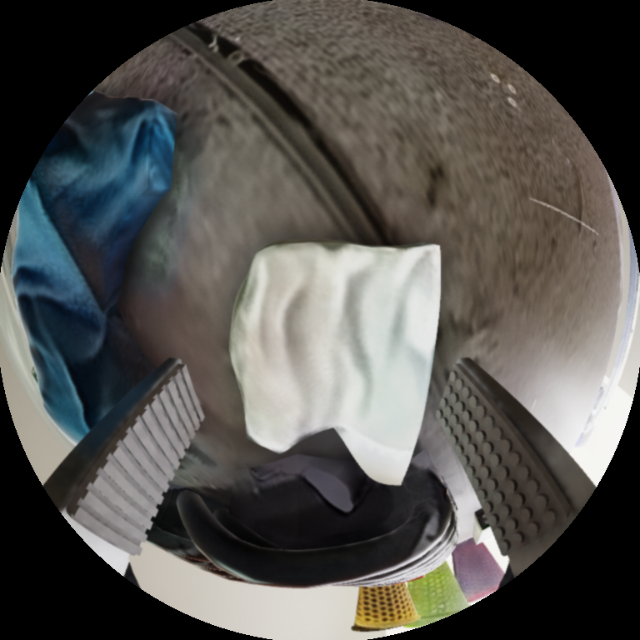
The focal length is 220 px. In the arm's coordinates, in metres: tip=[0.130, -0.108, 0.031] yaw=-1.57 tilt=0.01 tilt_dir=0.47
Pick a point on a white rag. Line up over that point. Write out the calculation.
White rag: pixel (295, 382)
Going straight down, the gripper lands at: (319, 365)
Gap right in the image ≈ -0.009 m
Gap up in the image ≈ -0.008 m
Image right, in the arm's axes = (cos(yaw), sin(yaw)) = (cos(-1.57), sin(-1.57)) = (0.001, -1.000)
Image up, in the arm's axes = (-sin(yaw), cos(yaw)) = (1.000, 0.001)
Move = gap right × image right + gap up × image up = -0.009 × (0.001, -1.000) + (-0.008) × (1.000, 0.001) = (-0.008, 0.009) m
New position = tip + move = (0.130, -0.108) + (-0.008, 0.009) = (0.122, -0.099) m
Distance to move = √((-0.008)² + 0.009²) = 0.012 m
Lined up before the move (within 0.02 m)? 0.012 < 0.02, so yes
